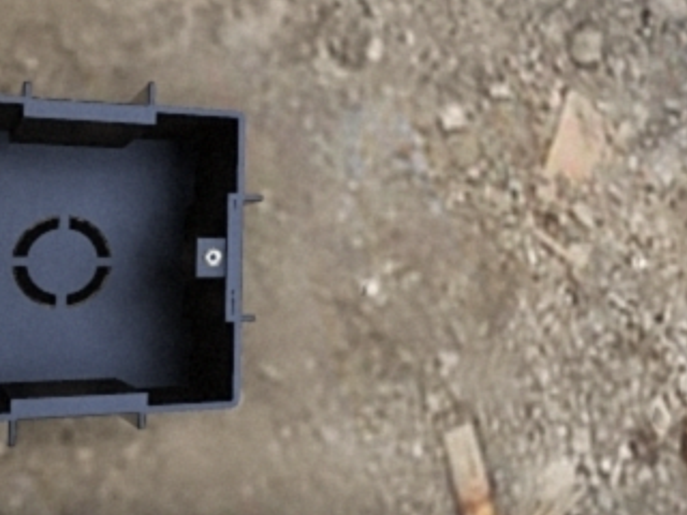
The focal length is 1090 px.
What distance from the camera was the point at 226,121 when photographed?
24.8cm

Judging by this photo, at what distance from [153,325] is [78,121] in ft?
0.21

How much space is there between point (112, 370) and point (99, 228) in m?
0.03

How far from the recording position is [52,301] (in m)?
0.27

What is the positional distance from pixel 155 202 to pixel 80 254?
0.071ft

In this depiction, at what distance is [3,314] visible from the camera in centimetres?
26.9

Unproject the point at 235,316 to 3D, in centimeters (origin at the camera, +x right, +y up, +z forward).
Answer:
(-2.3, -1.2, 24.2)

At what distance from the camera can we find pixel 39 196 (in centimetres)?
27.2

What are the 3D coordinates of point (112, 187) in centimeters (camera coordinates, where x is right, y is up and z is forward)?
(-5.6, 1.8, 27.8)

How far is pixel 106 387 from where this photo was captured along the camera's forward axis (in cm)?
25.1

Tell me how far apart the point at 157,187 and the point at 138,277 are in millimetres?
23

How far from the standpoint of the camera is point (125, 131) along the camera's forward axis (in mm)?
249

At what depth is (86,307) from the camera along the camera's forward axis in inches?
10.84

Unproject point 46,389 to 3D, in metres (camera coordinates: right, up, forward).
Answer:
(-0.063, -0.027, 0.248)

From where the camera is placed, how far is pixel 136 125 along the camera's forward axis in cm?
23.9

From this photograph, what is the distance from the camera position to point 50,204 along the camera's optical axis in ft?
0.90
